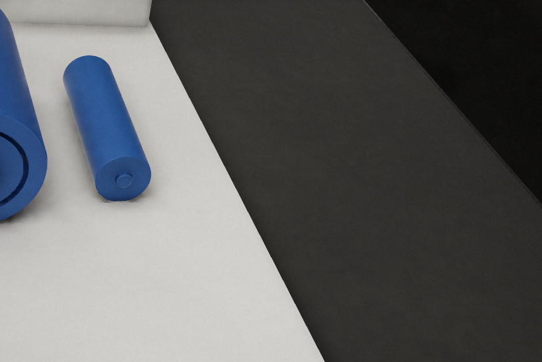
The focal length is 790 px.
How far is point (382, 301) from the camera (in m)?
0.204
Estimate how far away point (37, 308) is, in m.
0.171
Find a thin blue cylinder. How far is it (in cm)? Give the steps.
Location: (111, 128)
Edges: (80, 138), (130, 118)
Apparent size = √((130 − 80)² + (138 − 118)²) = 54 px
Physical size ≈ 1.4 cm
Distance = focal length × physical size / apparent size = 790 × 1.4 / 54 = 20.5 cm
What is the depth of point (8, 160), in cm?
17.7
